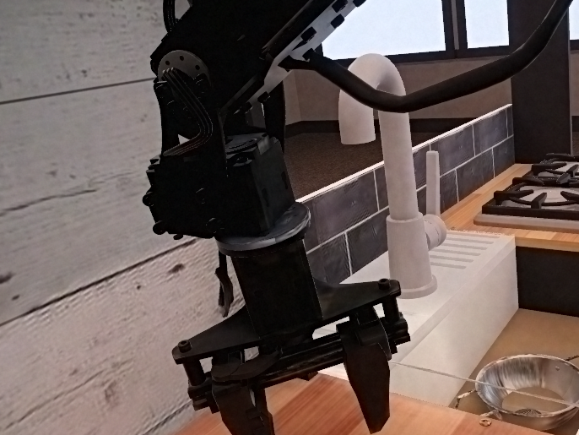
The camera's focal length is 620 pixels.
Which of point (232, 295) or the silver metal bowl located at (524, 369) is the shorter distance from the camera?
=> Point (232, 295).
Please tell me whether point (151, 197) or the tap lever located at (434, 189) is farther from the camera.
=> The tap lever located at (434, 189).
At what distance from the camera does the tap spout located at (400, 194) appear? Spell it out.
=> Five hundred forty-two millimetres.
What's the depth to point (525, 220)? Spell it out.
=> Six hundred seventy-eight millimetres.
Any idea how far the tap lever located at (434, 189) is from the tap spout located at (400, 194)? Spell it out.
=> Sixty-eight millimetres.
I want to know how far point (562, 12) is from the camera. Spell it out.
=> One hundred forty-one millimetres.
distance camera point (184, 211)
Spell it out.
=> Two hundred thirty-seven millimetres.
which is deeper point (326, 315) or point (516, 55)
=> Point (326, 315).
